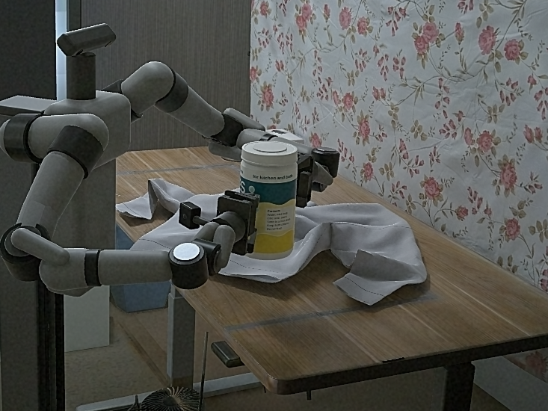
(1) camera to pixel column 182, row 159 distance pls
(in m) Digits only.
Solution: 3.03
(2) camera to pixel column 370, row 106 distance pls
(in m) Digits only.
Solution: 2.78
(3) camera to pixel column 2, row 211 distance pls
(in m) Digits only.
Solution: 2.14
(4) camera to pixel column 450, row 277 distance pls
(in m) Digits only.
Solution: 2.24
